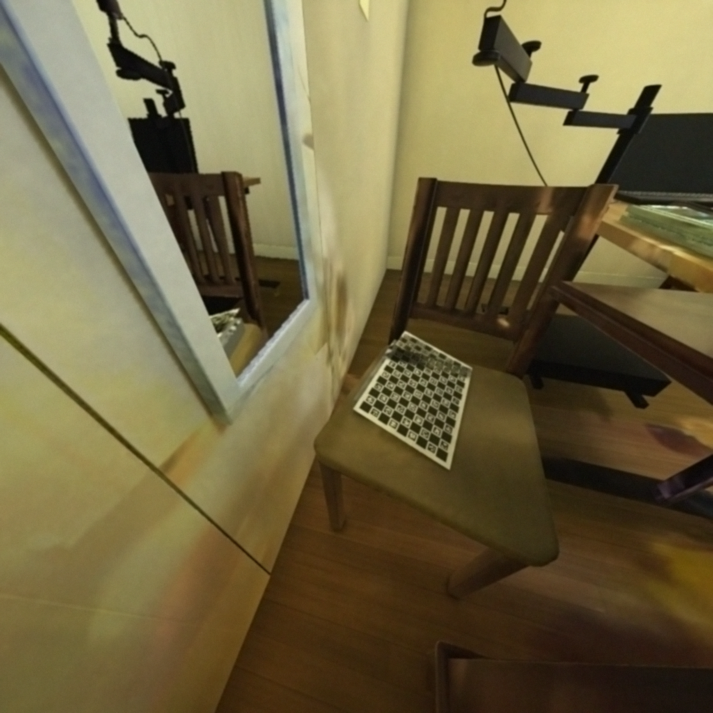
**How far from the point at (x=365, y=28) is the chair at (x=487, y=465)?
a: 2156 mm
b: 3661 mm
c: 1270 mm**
c

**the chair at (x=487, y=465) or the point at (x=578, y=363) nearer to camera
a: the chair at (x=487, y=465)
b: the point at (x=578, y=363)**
a

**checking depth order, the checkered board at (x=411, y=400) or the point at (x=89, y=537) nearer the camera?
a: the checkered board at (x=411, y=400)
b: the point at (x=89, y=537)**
b

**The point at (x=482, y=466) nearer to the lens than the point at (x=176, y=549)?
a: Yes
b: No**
b

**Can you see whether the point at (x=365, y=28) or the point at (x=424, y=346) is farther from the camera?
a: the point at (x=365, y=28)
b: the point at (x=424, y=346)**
a

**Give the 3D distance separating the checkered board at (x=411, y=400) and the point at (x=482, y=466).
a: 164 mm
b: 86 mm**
a

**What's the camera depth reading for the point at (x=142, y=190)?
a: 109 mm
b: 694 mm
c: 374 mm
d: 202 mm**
d

